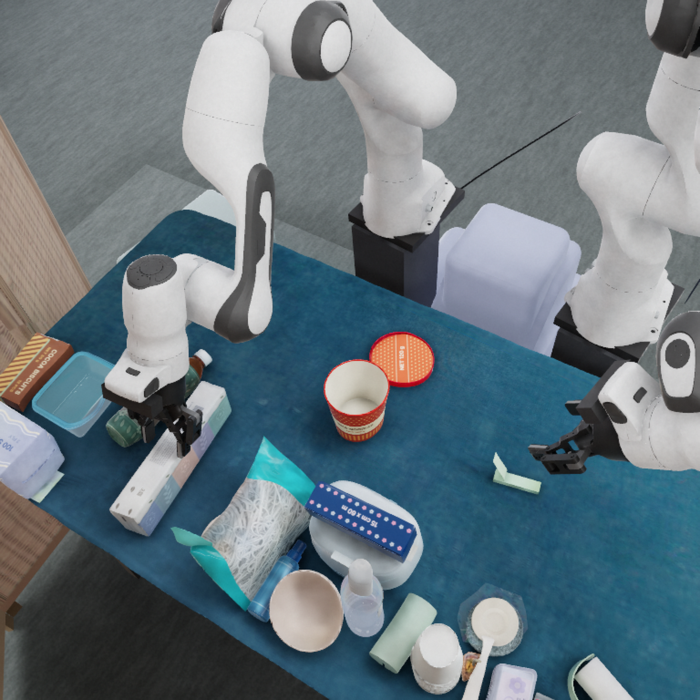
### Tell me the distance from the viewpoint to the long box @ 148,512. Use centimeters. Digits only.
117.8

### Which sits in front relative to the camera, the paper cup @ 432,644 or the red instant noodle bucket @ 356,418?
paper cup

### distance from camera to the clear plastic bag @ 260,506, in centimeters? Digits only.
111.3

